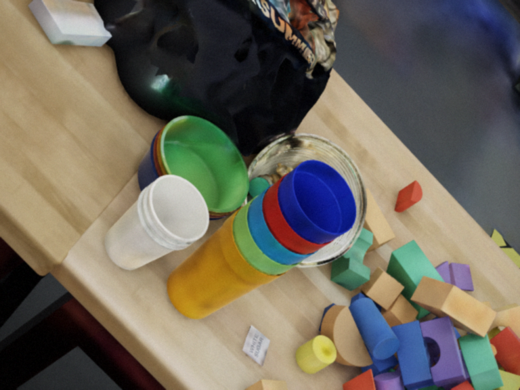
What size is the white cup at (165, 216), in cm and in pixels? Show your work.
Real size ≈ 12.8 cm
Edges: (109, 256), (200, 193)
Apparent size = √((200 − 109)² + (256 − 193)²) = 111 px
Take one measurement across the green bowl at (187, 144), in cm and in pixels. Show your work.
Real size ≈ 12.9 cm
Edges: (165, 126), (245, 197)
Apparent size = √((245 − 165)² + (197 − 126)²) = 107 px
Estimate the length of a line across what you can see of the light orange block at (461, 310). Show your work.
Real size ≈ 10.4 cm
Edges: (418, 284), (489, 327)
Apparent size = √((489 − 418)² + (327 − 284)²) = 83 px
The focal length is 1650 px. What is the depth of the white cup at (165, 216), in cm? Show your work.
Distance from the camera = focal length × real size ÷ apparent size = 1650 × 12.8 ÷ 111 = 190.3 cm
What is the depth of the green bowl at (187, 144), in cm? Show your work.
Distance from the camera = focal length × real size ÷ apparent size = 1650 × 12.9 ÷ 107 = 198.9 cm
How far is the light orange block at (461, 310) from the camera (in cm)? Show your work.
Distance from the camera = focal length × real size ÷ apparent size = 1650 × 10.4 ÷ 83 = 206.7 cm
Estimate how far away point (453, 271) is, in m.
2.235
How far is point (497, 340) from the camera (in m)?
2.117
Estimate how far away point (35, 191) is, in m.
1.858
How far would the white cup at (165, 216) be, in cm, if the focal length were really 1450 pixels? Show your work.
Distance from the camera = focal length × real size ÷ apparent size = 1450 × 12.8 ÷ 111 = 167.2 cm
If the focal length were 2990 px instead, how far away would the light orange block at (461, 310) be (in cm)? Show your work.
Distance from the camera = focal length × real size ÷ apparent size = 2990 × 10.4 ÷ 83 = 374.7 cm
